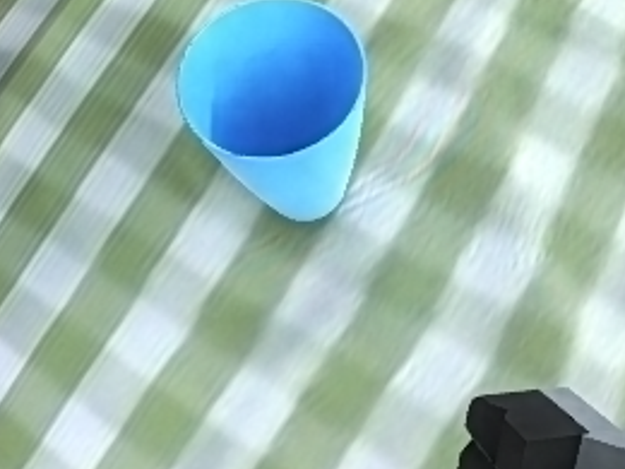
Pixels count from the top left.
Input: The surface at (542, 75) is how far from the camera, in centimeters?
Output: 39 cm
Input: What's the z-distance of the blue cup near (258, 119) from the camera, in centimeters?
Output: 35 cm
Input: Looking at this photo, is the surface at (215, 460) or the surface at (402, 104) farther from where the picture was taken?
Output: the surface at (402, 104)
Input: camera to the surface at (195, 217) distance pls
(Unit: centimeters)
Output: 38 cm
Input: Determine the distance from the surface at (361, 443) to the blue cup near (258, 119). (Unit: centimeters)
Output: 16 cm
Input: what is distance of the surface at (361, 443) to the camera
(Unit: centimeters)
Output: 33 cm
